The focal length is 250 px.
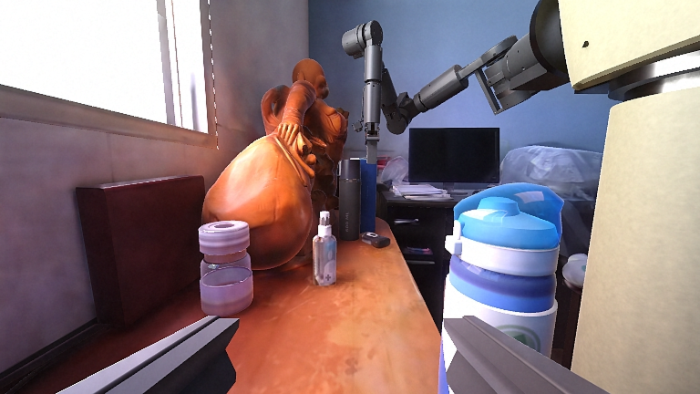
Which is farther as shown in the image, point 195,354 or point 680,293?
point 680,293

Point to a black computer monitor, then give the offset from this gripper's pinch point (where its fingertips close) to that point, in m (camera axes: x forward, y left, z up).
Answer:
(439, 147), offset (1.263, -0.499, 0.332)

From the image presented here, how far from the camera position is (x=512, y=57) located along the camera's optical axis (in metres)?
0.527

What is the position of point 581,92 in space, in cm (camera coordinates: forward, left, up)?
(34.2, -32.1, 14.4)

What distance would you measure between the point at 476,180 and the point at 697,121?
1181 mm

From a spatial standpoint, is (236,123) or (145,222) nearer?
(145,222)

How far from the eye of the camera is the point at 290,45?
1210 millimetres

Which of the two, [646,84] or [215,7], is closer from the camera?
[646,84]

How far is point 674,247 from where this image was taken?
234mm

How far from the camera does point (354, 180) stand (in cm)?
70.1

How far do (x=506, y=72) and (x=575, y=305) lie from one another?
1072 mm

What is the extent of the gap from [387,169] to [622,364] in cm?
125.3

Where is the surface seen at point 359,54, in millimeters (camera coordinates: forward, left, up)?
(710, -27, 409)

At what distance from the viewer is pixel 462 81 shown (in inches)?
26.81

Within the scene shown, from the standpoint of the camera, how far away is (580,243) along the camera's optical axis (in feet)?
3.559

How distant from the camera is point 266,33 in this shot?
0.909 m

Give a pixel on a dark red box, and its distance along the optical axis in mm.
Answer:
(132, 267), 341 mm

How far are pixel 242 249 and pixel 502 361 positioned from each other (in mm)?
366

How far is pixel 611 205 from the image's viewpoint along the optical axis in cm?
28.5
